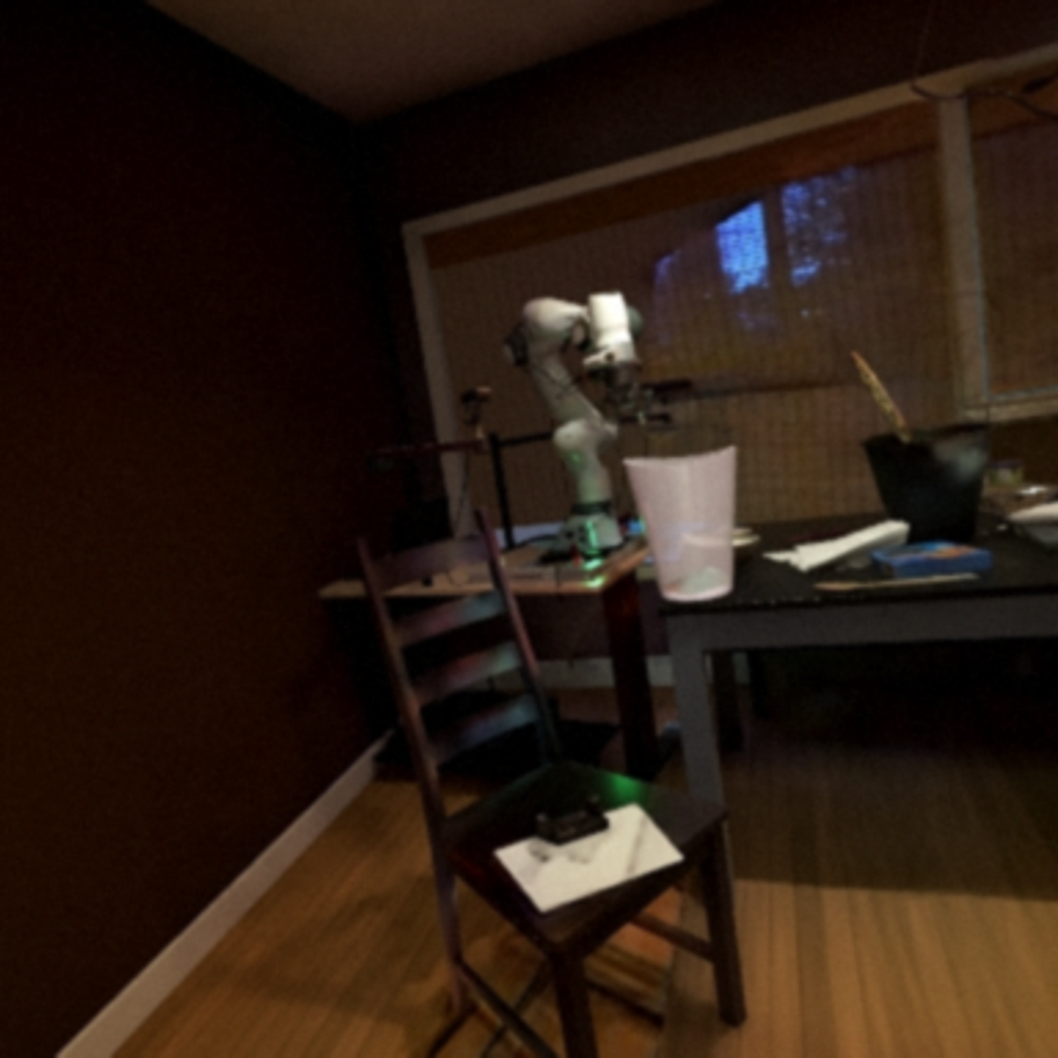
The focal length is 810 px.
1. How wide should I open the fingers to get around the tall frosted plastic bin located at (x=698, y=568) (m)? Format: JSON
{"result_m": 0.20}
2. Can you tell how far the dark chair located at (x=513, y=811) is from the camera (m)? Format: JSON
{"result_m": 1.65}
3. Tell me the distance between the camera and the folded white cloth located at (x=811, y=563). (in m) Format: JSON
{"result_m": 1.89}
